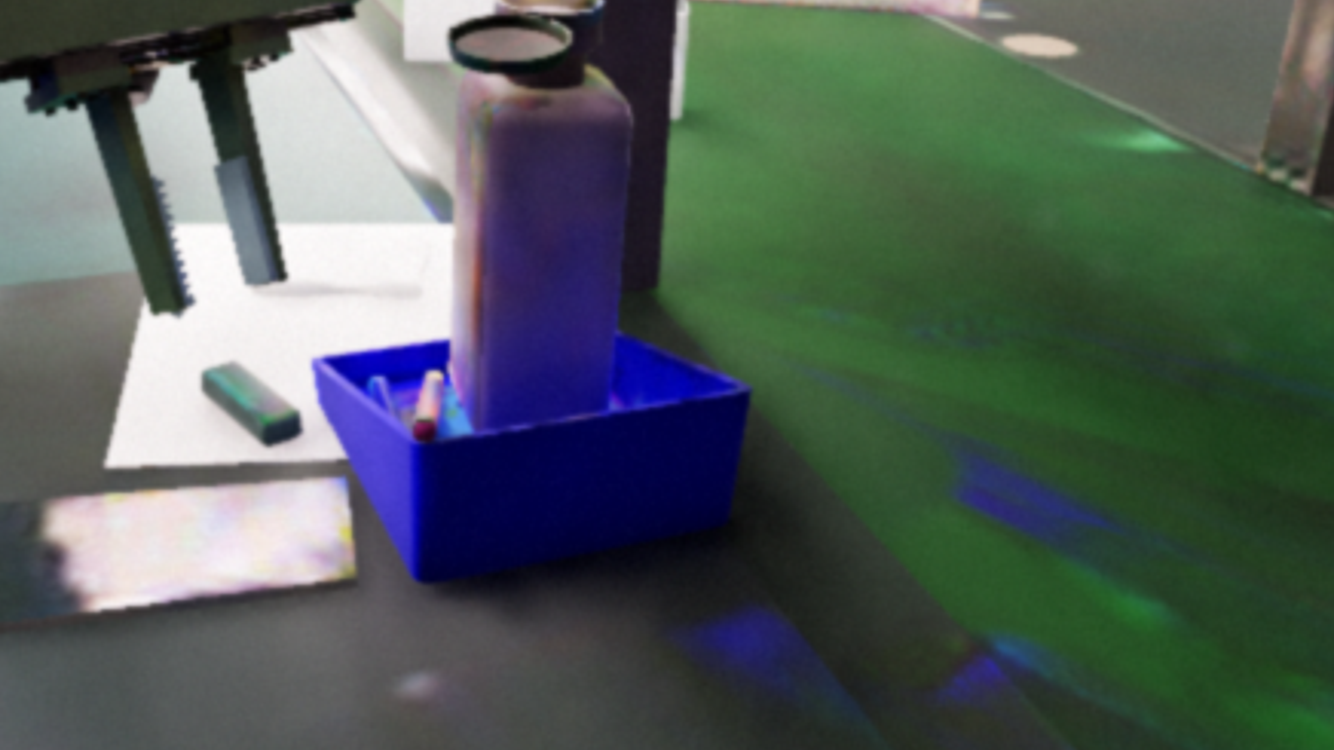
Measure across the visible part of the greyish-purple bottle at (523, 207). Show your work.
True size ≈ 6.0 cm
Edges: (453, 208), (624, 207)
Size in the image = √((624 - 453)² + (208 - 207)²) = 171 px
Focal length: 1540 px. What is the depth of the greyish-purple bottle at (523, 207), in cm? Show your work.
Distance = focal length × true size / size in the image = 1540 × 6.0 / 171 = 54.0 cm
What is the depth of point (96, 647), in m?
0.431
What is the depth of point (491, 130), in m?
0.478
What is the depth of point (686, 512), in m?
0.484
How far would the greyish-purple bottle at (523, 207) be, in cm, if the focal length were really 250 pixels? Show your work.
Distance = focal length × true size / size in the image = 250 × 6.0 / 171 = 8.8 cm
